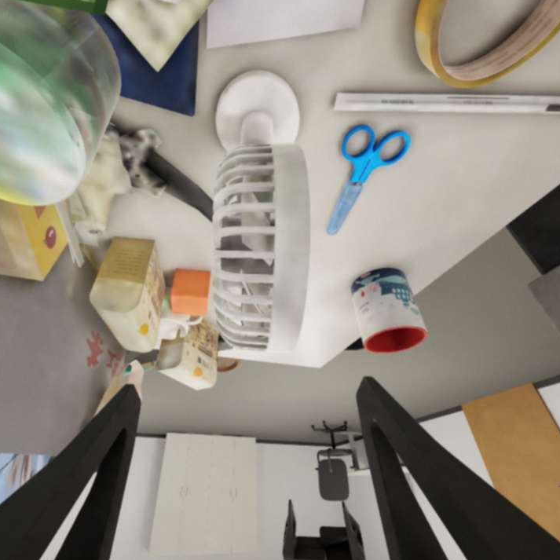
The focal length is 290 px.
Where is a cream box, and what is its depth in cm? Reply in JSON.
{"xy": [122, 285], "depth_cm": 31.9}
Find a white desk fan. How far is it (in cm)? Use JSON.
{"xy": [249, 118], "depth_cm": 22.6}
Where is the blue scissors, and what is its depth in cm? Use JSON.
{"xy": [364, 159], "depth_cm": 27.2}
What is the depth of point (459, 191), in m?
0.31
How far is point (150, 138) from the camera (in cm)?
26.3
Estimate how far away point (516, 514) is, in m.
0.06
